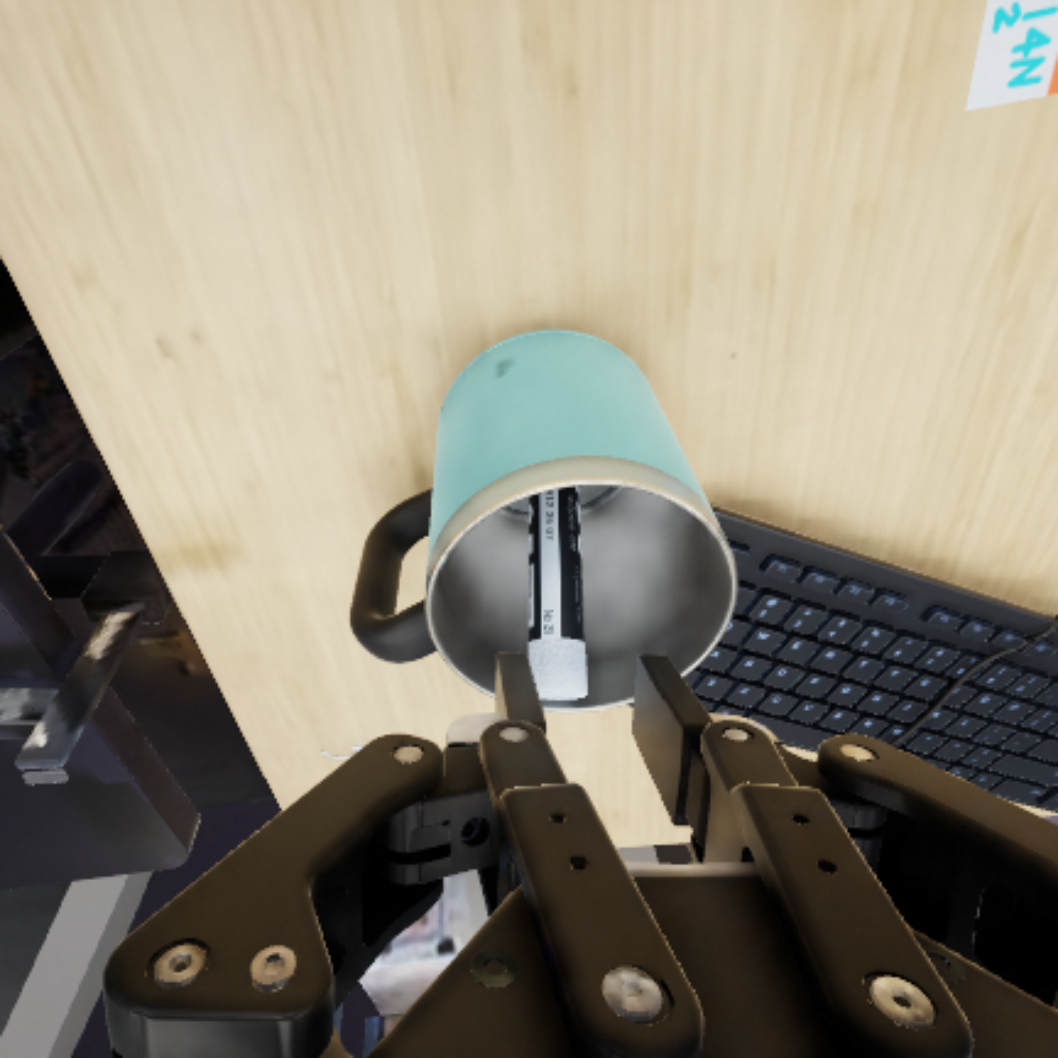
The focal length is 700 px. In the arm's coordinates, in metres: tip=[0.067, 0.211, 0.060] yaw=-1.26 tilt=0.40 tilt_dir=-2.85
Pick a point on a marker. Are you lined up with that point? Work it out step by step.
Marker: pixel (549, 637)
Spot straight below the gripper: (550, 514)
Error right in the picture ≈ -0.002 m
Error up in the picture ≈ -0.022 m
Picture right, in the arm's axes = (cos(yaw), sin(yaw)) = (cos(-1.26), sin(-1.26)) = (0.306, -0.952)
Picture up, in the arm's axes = (-sin(yaw), cos(yaw)) = (0.952, 0.306)
Move = error right × picture right + error up × picture up = -0.002 × (0.306, -0.952) + (-0.022) × (0.952, 0.306) = (-0.022, -0.005) m
New position = tip + move = (0.067, 0.211) + (-0.022, -0.005) = (0.045, 0.206) m
Length of the move = √((-0.022)² + (-0.005)²) = 0.023 m
Lined up (within 0.02 m)? 0.023 ≥ 0.02, so no
